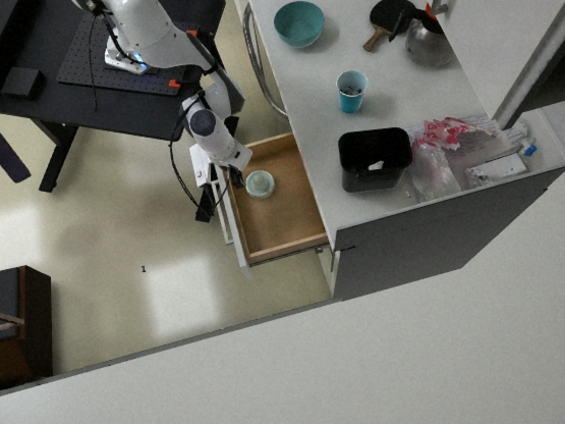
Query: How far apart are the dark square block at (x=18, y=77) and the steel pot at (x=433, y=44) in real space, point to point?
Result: Roughly 1.39 m
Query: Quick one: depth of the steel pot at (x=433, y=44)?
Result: Roughly 1.48 m
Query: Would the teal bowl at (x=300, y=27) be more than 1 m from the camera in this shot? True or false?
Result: True
